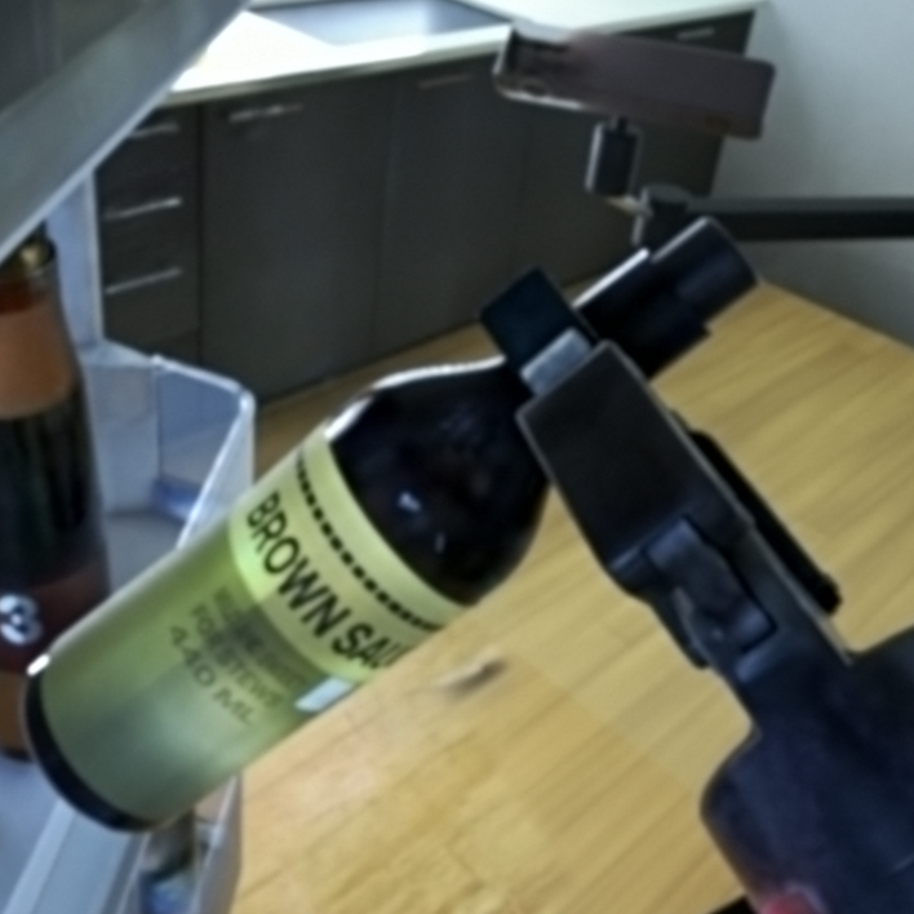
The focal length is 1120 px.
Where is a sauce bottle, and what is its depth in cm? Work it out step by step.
Location: (124, 718)
Endpoints: (225, 510), (367, 682)
Span in the image = sqrt((367 - 225)^2 + (682 - 510)^2) = 223 px
Physical span: about 6.0 cm
Distance = focal length * physical span / span in the image = 1120 * 6.0 / 223 = 30.1 cm
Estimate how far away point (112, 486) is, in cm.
60.4
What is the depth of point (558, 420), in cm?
24.0
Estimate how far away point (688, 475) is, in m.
0.20
